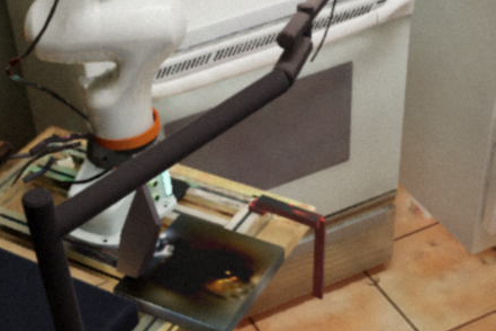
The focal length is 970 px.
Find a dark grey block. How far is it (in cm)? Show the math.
Location: (144, 220)
Opposite edges: (129, 275), (150, 193)
Span in the image = √((150 − 129)² + (275 − 193)²) = 85 px
True span ≈ 13.2 cm
Depth = focal length × true span ÷ span in the image = 970 × 13.2 ÷ 85 = 150.6 cm
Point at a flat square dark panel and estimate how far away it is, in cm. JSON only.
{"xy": [187, 270], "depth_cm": 154.6}
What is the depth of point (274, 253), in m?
1.56
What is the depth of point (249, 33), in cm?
197.5
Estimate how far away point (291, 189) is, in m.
2.31
